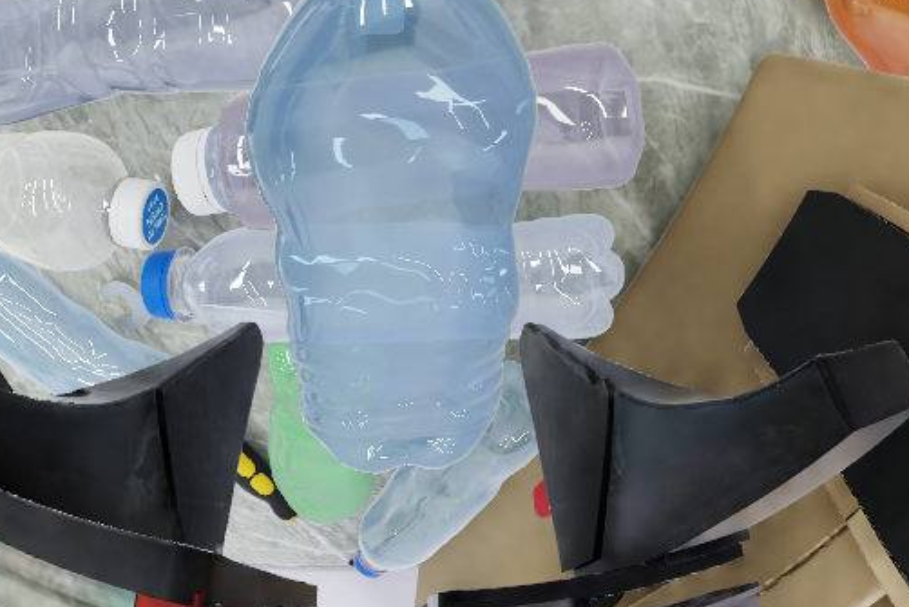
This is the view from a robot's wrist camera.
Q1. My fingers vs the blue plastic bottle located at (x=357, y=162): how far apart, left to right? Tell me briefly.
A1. Estimate: 0.7 cm left.

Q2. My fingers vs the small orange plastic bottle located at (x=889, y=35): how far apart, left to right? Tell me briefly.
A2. Estimate: 21.8 cm right.

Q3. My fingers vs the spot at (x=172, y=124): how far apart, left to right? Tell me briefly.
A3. Estimate: 10.4 cm left.

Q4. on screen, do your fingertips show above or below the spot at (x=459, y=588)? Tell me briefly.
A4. The fingertips appear above the spot at (x=459, y=588) in the 2D image.

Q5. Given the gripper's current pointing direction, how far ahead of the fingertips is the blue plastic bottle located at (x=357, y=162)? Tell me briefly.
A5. Around 1.2 cm forward.

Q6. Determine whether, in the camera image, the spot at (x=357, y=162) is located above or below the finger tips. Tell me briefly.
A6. In the camera image, the spot at (x=357, y=162) is above the finger tips.

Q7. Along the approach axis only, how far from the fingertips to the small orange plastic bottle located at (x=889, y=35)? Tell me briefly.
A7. 6.3 cm in the pointing direction.

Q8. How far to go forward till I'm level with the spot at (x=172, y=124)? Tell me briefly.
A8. 9.4 cm along the approach axis.

